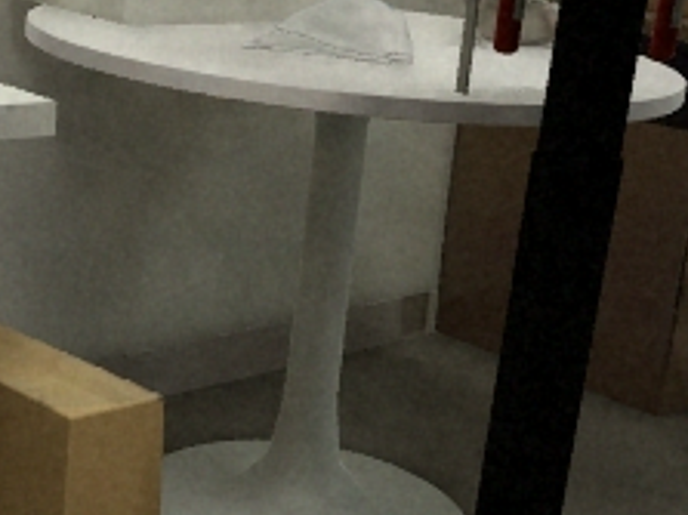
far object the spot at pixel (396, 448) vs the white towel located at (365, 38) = the spot at pixel (396, 448)
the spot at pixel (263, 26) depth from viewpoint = 2.09 m
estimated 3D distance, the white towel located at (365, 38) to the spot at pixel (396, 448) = 0.93 m
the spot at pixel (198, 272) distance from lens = 2.63 m
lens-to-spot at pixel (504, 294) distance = 3.03 m
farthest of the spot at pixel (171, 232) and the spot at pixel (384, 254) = the spot at pixel (384, 254)
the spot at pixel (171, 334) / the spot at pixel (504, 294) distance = 0.77 m
